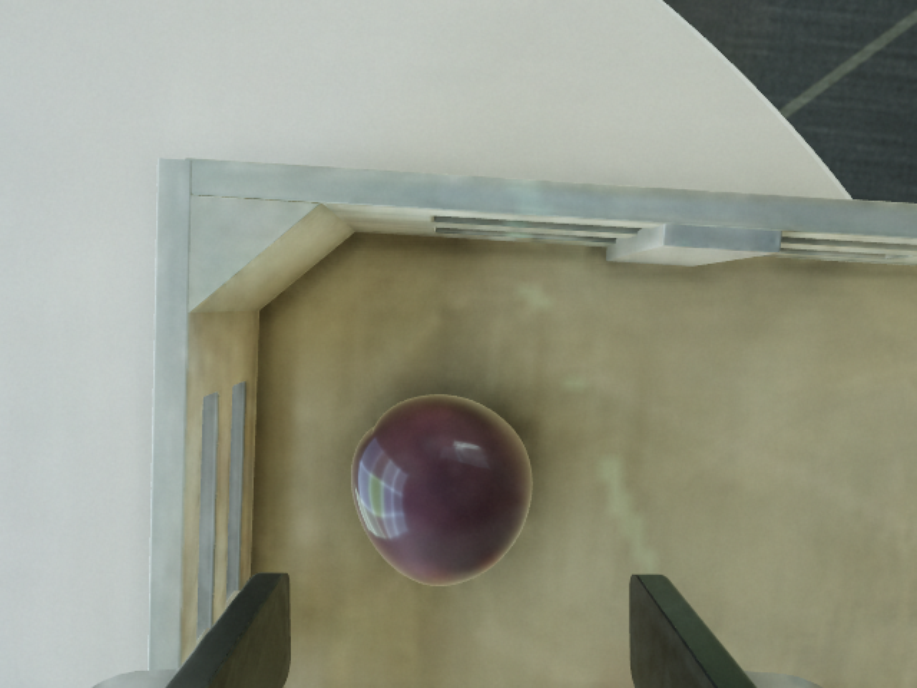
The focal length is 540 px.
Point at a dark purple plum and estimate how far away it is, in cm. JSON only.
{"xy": [414, 476], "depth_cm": 14.0}
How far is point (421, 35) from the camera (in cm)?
18.4
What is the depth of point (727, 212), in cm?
13.5
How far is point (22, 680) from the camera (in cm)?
19.9
